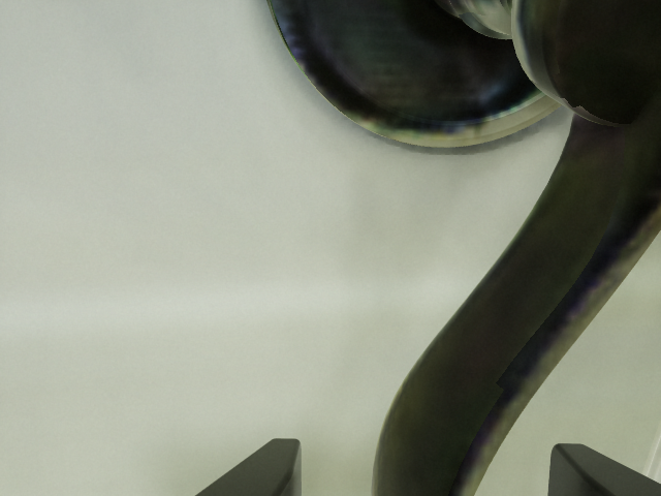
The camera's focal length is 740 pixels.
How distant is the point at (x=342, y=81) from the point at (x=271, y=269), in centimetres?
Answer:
3.8 centimetres
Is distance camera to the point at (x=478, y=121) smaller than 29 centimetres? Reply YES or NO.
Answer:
YES
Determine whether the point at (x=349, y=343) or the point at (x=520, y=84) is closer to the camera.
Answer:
The point at (x=520, y=84)
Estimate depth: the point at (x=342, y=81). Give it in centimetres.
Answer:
11.8 centimetres
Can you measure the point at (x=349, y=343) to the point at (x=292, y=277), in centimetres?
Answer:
2.1 centimetres
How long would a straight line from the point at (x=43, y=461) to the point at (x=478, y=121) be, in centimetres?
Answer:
10.6 centimetres
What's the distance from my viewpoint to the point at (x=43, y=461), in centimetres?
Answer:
14.6 centimetres
